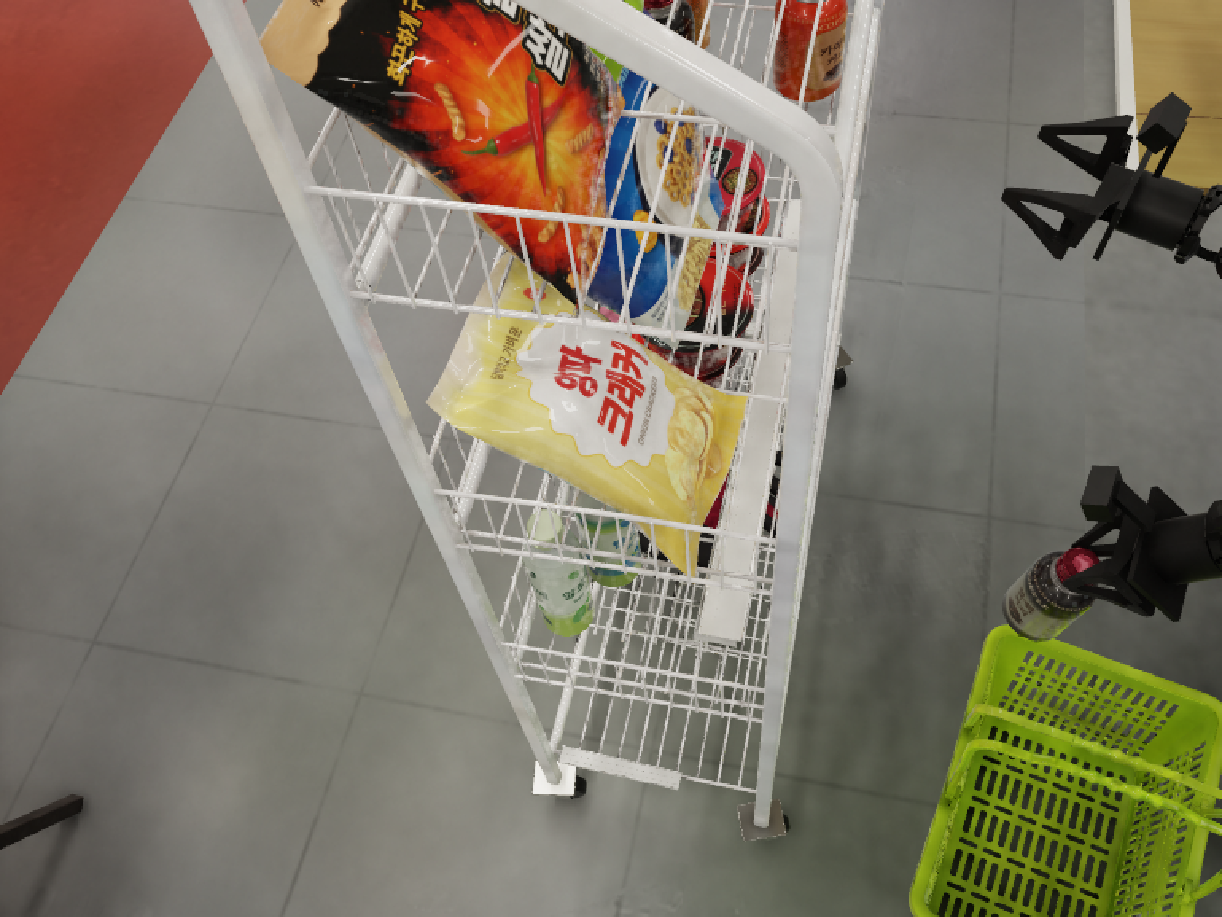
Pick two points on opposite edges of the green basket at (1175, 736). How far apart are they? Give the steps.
True span ≈ 29.4 cm
Edge pixels: (1065, 643), (1065, 894)
Span in pixels = 894 − 643 = 251 px
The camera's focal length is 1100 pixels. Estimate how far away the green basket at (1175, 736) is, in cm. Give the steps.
Distance from the camera = focal length × true span / span in pixels = 1100 × 29.4 / 251 = 128.8 cm
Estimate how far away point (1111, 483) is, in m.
0.936
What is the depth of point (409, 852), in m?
1.344
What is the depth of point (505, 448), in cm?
73.6
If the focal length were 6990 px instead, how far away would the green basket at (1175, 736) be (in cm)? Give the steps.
Distance from the camera = focal length × true span / span in pixels = 6990 × 29.4 / 251 = 818.7 cm
